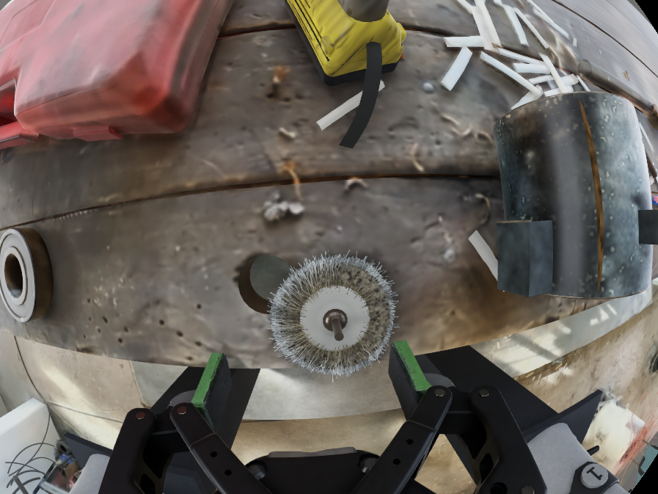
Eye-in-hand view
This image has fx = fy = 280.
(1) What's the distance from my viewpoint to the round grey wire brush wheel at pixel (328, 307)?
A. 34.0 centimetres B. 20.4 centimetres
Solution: B
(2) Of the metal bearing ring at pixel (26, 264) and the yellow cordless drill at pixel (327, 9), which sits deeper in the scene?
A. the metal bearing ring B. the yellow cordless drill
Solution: A
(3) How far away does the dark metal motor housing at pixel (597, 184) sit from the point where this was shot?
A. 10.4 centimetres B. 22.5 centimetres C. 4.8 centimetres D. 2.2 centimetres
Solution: A
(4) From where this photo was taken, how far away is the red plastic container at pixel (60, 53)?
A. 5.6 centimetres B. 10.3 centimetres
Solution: B
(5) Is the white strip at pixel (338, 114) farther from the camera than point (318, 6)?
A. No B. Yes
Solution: B
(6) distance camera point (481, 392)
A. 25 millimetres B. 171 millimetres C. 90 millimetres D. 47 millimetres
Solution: C
